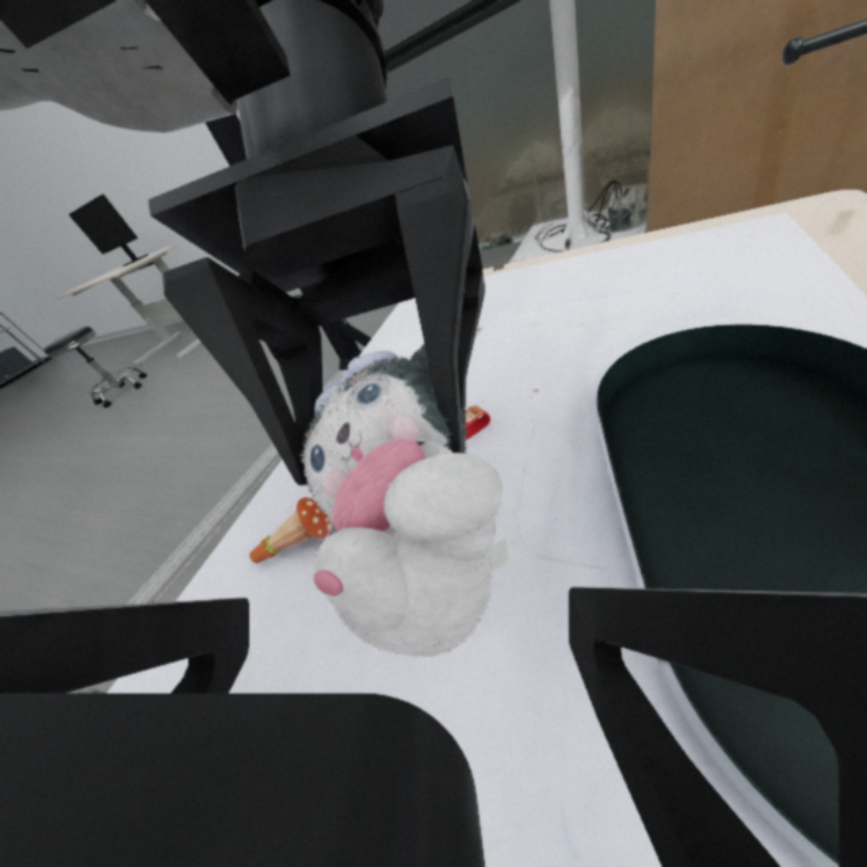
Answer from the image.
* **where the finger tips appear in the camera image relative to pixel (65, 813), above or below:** above
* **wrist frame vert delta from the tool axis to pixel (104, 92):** up 8.7in
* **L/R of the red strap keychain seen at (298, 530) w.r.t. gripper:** left
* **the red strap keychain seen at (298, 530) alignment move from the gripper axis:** left 3.7in / down 1.0in
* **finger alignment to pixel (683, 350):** right 8.1in / up 4.5in
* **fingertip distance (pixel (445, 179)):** 4.6in
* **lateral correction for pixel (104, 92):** left 6.4in
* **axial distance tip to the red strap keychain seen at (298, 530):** 7.4in
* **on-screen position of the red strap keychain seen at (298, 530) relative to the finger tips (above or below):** above
